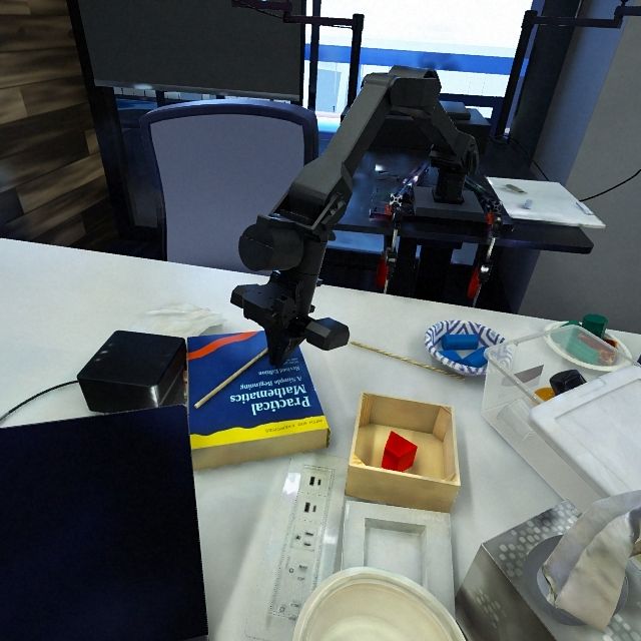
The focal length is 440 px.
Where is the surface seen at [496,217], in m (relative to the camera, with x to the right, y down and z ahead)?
(0.344, -0.201, 0.871)

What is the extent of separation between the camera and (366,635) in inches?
16.35

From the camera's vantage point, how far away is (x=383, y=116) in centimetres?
61.6

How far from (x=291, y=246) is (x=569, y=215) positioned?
755 mm

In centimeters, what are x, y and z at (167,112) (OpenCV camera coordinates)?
(-37.0, -50.3, 107.7)

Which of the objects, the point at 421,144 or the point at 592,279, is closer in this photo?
the point at 421,144

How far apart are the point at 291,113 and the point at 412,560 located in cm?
88.6

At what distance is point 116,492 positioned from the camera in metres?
0.41

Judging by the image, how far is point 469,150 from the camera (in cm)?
87.5

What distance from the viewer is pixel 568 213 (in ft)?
3.30

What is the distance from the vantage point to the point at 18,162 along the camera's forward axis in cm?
199.7

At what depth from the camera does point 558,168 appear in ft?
6.05

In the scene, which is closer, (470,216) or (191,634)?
(191,634)

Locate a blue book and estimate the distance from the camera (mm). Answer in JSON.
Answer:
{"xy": [281, 410], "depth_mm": 621}

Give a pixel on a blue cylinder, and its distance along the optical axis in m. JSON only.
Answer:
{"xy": [453, 339], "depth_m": 0.804}

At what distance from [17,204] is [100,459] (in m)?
2.10

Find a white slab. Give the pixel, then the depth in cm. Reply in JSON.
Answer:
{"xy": [564, 205], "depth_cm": 105.0}

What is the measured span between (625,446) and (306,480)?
0.38 metres

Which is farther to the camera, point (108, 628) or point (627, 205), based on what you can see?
point (627, 205)

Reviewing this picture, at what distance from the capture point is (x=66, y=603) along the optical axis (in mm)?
397
